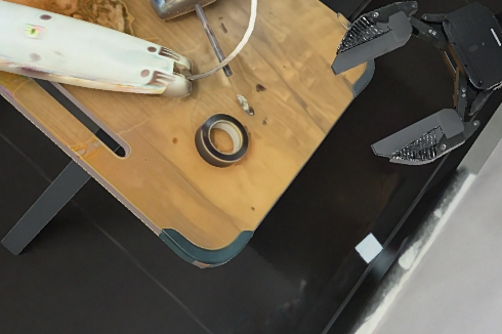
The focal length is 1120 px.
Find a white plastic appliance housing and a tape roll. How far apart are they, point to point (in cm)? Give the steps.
White plastic appliance housing: at (9, 28), depth ≈ 111.3 cm
Tape roll: at (219, 122), depth ≈ 121.6 cm
Difference in the image plane ≈ 22.3 cm
Depth difference = 121.6 − 111.3 = 10.3 cm
Distance = √(difference in the image plane² + depth difference²) = √(22.3² + 10.3²) = 24.6 cm
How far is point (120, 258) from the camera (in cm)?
166.4
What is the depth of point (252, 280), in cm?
175.4
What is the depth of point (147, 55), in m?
1.172
